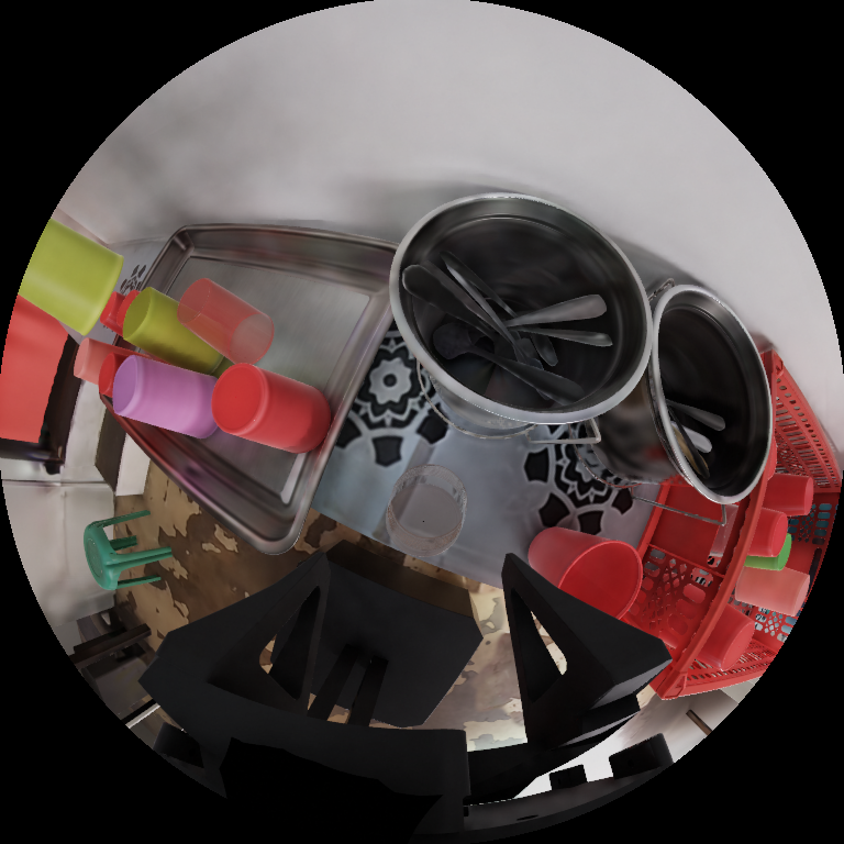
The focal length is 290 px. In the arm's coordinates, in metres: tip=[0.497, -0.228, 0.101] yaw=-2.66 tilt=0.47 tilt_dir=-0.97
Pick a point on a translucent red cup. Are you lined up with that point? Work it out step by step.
Translucent red cup: at (221, 330)
Going straight down, the gripper lands at: (424, 529)
Offset right in the picture ≈ -0.198 m
Offset up in the picture ≈ 0.165 m
Picture right, in the arm's axes = (cos(yaw), sin(yaw)) = (cos(-2.66), sin(-2.66)) = (-0.886, -0.463)
Picture up, in the arm's axes = (-sin(yaw), cos(yaw)) = (0.463, -0.886)
Move = offset right · picture right + offset up · picture up = -0.198 · (-0.886, -0.463) + 0.165 · (0.463, -0.886) = (0.252, -0.055) m
New position = tip + move = (0.497, -0.228) + (0.252, -0.055) = (0.749, -0.283) m
Distance to move = √(0.252² + (-0.055)²) = 0.258 m
Lined up (within 0.02 m)? 0.258 ≥ 0.02, so no
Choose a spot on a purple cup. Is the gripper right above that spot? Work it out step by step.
Purple cup: at (144, 399)
Going straight down, the gripper lands at: (424, 529)
Offset right in the picture ≈ -0.256 m
Offset up in the picture ≈ 0.090 m
Picture right, in the arm's axes = (cos(yaw), sin(yaw)) = (cos(-2.66), sin(-2.66)) = (-0.886, -0.463)
Picture up, in the arm's axes = (-sin(yaw), cos(yaw)) = (0.463, -0.886)
Move = offset right · picture right + offset up · picture up = -0.256 · (-0.886, -0.463) + 0.090 · (0.463, -0.886) = (0.268, 0.039) m
New position = tip + move = (0.497, -0.228) + (0.268, 0.039) = (0.765, -0.189) m
Distance to move = √(0.268² + 0.039²) = 0.271 m
Lined up (within 0.02 m)? 0.271 ≥ 0.02, so no
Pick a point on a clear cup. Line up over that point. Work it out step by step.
Clear cup: at (420, 512)
Going straight down, the gripper lands at: (424, 529)
Offset right in the picture ≈ -0.002 m
Offset up in the picture ≈ 0.011 m
Picture right, in the arm's axes = (cos(yaw), sin(yaw)) = (cos(-2.66), sin(-2.66)) = (-0.886, -0.463)
Picture up, in the arm's axes = (-sin(yaw), cos(yaw)) = (0.463, -0.886)
Move = offset right · picture right + offset up · picture up = -0.002 · (-0.886, -0.463) + 0.011 · (0.463, -0.886) = (0.007, -0.009) m
New position = tip + move = (0.497, -0.228) + (0.007, -0.009) = (0.504, -0.237) m
Distance to move = √(0.007² + (-0.009)²) = 0.011 m
Lined up before the move (within 0.02 m)? 0.011 < 0.02, so yes
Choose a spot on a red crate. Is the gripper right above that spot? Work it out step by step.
Red crate: at (688, 546)
Going straight down, the gripper lands at: (424, 529)
Offset right in the picture ≈ 0.252 m
Offset up in the picture ≈ -0.048 m
Picture right, in the arm's axes = (cos(yaw), sin(yaw)) = (cos(-2.66), sin(-2.66)) = (-0.886, -0.463)
Picture up, in the arm's axes = (-sin(yaw), cos(yaw)) = (0.463, -0.886)
Move = offset right · picture right + offset up · picture up = 0.252 · (-0.886, -0.463) + (-0.048) · (0.463, -0.886) = (-0.245, -0.074) m
New position = tip + move = (0.497, -0.228) + (-0.245, -0.074) = (0.252, -0.302) m
Distance to move = √((-0.245)² + (-0.074)²) = 0.256 m
Lined up (within 0.02 m)? 0.256 ≥ 0.02, so no
